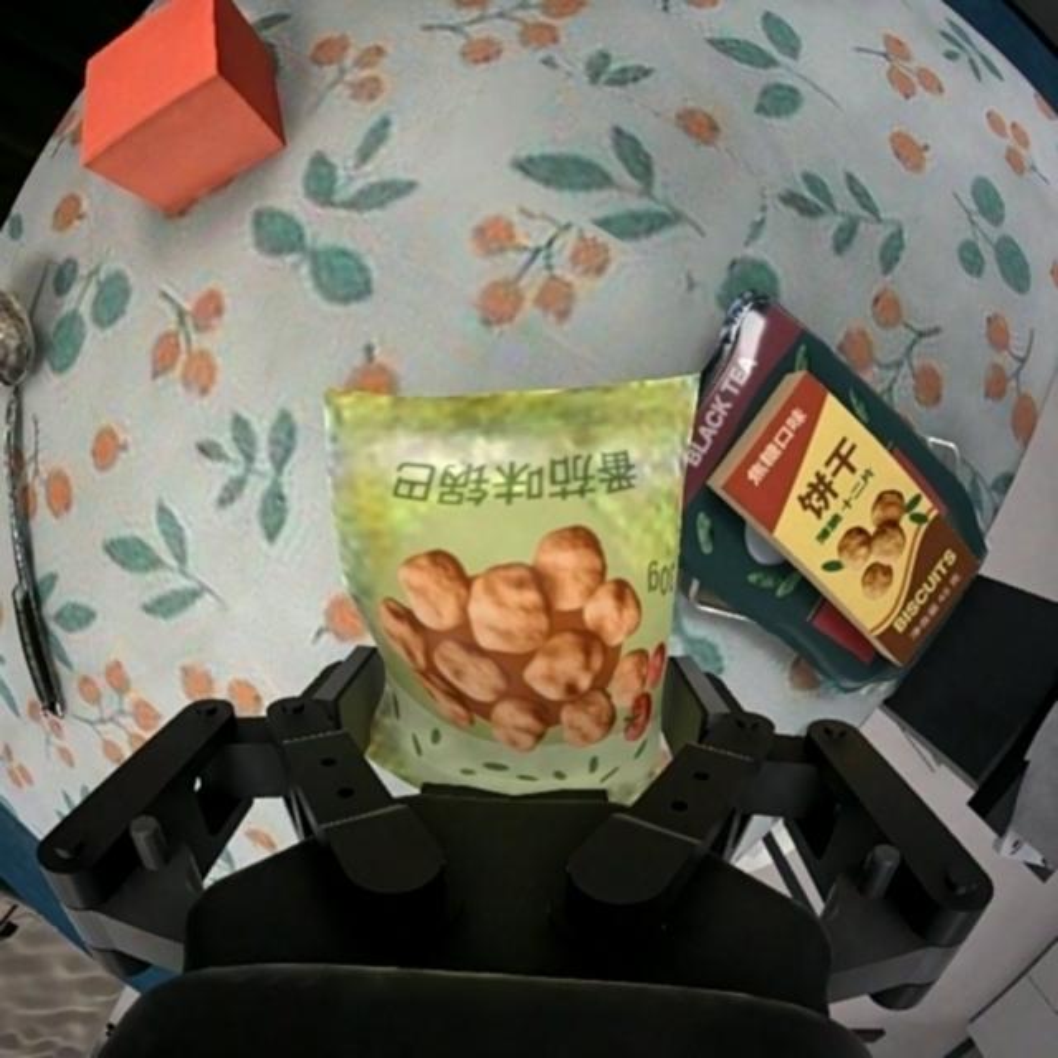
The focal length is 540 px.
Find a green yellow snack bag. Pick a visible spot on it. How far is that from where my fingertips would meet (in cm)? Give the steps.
Where the fingertips would meet: pixel (523, 680), depth ~ 14.9 cm
Green yellow snack bag: pixel (480, 645), depth ~ 11.4 cm
Ahead = object depth - fingertip depth = 11.4 - 14.9 = -3.5 cm
Right of the fingertips ~ -0.9 cm
Down from the fingertips ~ -1.8 cm
Distance = sqrt(ahead**2 + right**2 + down**2) = sqrt((-3.5)**2 + (-0.9)**2 + (-1.8)**2) = 4.0 cm
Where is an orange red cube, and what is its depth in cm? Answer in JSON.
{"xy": [207, 118], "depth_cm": 14.6}
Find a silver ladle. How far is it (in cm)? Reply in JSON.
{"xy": [14, 356], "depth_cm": 20.5}
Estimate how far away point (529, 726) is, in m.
0.120
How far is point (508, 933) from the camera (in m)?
0.051
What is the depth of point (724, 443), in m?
0.185
